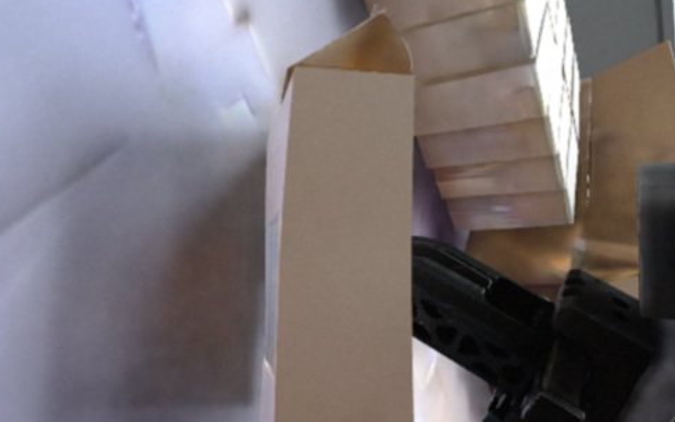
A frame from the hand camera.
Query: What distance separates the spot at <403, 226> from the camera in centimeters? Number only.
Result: 14.7
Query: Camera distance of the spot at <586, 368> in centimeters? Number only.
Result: 22.0
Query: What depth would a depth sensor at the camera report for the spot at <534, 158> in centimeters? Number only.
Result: 39.5
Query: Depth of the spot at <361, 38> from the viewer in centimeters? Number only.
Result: 16.5
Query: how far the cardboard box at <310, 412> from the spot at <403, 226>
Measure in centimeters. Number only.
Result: 5.2
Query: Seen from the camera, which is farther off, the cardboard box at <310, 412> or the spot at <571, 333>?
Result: spot at <571, 333>
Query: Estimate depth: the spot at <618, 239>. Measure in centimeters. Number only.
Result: 42.7
